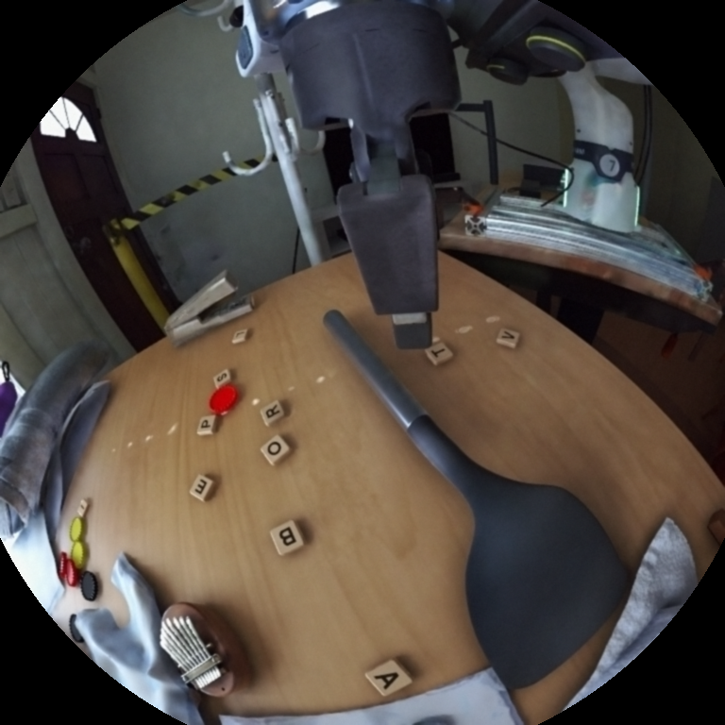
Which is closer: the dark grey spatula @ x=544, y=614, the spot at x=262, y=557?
the dark grey spatula @ x=544, y=614
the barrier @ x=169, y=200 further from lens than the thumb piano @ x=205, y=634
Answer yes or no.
yes
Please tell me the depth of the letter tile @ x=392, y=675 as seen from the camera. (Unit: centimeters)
7.4 cm
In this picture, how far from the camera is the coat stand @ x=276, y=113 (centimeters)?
39.4 cm
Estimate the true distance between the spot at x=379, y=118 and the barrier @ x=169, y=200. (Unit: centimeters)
109.9 cm
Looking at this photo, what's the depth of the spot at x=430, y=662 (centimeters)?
7.9 cm
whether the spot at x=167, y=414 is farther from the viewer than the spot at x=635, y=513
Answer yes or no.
yes
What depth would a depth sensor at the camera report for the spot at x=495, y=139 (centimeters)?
25.0 cm
